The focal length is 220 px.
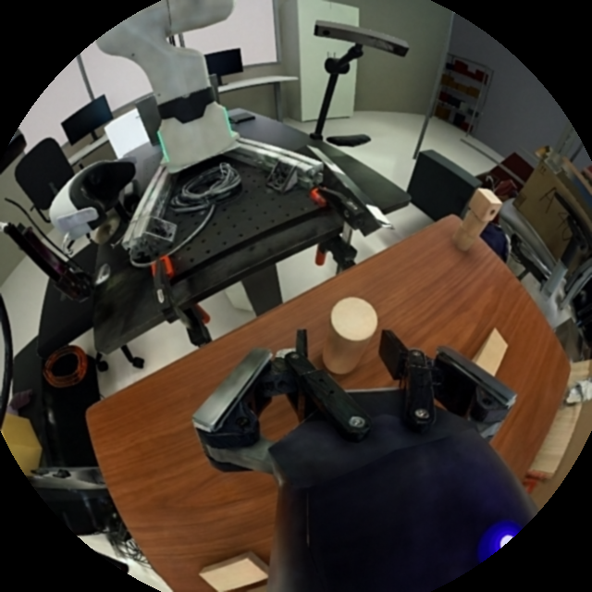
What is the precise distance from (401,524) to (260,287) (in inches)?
18.58

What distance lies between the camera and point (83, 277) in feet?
0.858

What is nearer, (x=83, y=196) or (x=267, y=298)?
(x=83, y=196)

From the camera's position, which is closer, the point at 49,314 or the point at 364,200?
the point at 364,200

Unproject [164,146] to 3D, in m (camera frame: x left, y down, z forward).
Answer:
(0.267, -0.303, 0.328)

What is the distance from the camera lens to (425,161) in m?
1.129

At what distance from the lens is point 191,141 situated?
1.058ft

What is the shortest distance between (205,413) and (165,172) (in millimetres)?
480

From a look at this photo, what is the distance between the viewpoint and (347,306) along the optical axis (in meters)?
0.145

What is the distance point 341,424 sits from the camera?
6.5 cm

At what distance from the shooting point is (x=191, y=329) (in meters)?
0.282

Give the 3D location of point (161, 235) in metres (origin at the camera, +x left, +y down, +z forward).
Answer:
(0.209, -0.094, 0.296)

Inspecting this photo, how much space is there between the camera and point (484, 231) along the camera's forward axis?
1.178 m

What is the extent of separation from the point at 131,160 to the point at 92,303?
1.766 ft

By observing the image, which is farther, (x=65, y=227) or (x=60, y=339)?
(x=60, y=339)

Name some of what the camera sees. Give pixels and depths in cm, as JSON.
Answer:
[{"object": "coiled grey cable", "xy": [184, 194], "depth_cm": 32.7}, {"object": "wooden cube", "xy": [488, 202], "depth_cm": 17.1}, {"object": "tall wooden cylinder", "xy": [362, 324], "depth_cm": 13.8}]

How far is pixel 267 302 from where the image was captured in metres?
0.544

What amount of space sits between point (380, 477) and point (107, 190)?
50.9 cm
